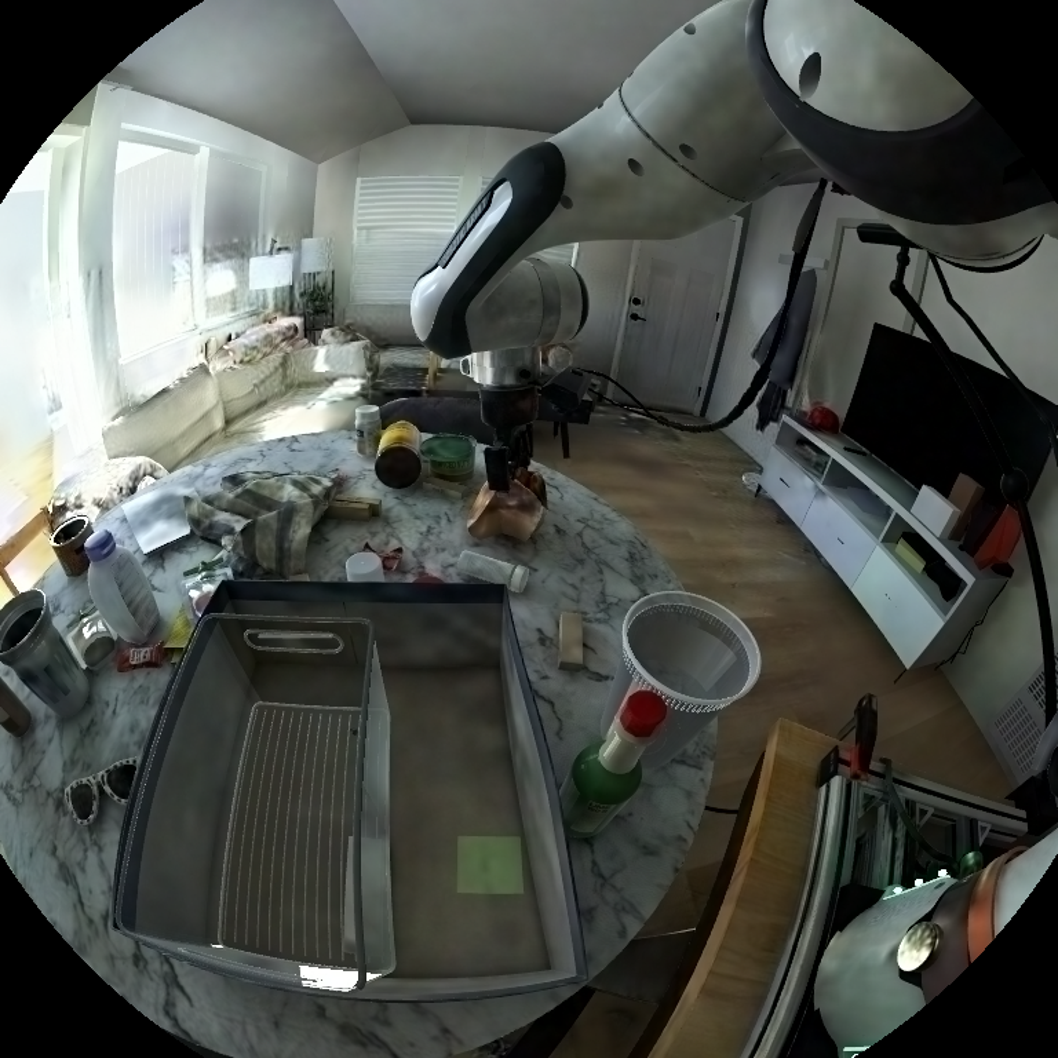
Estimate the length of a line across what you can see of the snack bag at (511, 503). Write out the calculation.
True size ≈ 10.1 cm
Endpoints: (475, 502), (546, 504)
Apparent size = sqrt((546 - 475)^2 + (504 - 502)^2) = 71 px
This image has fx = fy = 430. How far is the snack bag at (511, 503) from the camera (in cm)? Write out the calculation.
Depth = focal length * true size / apparent size = 430 * 10.1 / 71 = 61.2 cm
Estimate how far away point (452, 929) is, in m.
0.210
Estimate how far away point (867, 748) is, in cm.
32.1
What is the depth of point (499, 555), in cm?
58.9
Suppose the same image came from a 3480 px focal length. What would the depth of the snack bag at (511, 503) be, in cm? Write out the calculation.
Depth = focal length * true size / apparent size = 3480 * 10.1 / 71 = 495.0 cm
